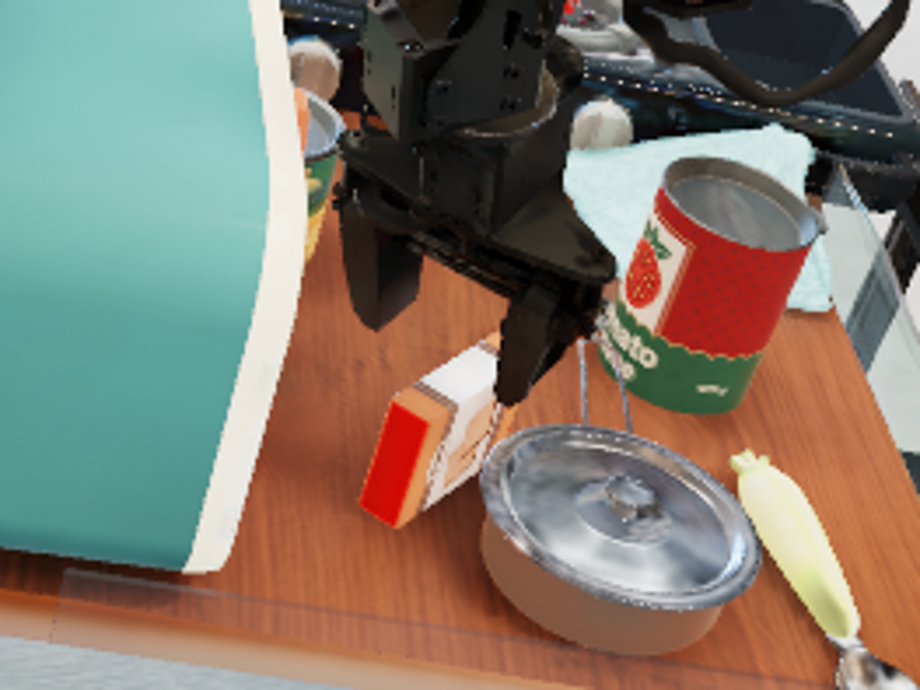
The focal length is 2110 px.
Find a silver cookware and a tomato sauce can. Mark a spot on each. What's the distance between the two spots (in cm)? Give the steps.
Silver cookware: pixel (666, 544), depth ≈ 72.2 cm
Tomato sauce can: pixel (673, 334), depth ≈ 83.1 cm
Gap across the image ≈ 8.3 cm
Depth gap = 83.1 - 72.2 = 10.9 cm
Distance = √(gap across the image² + depth gap²) = √(8.3² + 10.9²) = 13.7 cm
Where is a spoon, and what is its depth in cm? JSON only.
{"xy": [778, 495], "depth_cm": 78.3}
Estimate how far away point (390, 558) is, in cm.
72.8
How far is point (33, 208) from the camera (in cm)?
58.5
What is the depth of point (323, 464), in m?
0.763
